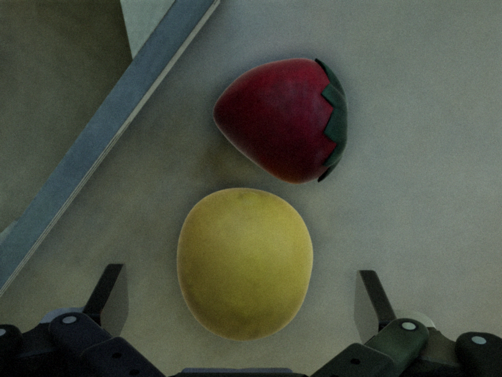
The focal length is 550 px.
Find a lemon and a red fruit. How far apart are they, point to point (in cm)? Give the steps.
Lemon: pixel (259, 280), depth ≈ 19.4 cm
Red fruit: pixel (268, 114), depth ≈ 18.9 cm
Difference in the image plane ≈ 5.7 cm
Depth difference = 19.4 − 18.9 = 0.5 cm
Total distance = √(difference in the image plane² + depth difference²) = √(5.7² + 0.5²) = 5.7 cm
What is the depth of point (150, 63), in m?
0.169
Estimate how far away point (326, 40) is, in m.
0.219
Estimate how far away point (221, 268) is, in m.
0.196
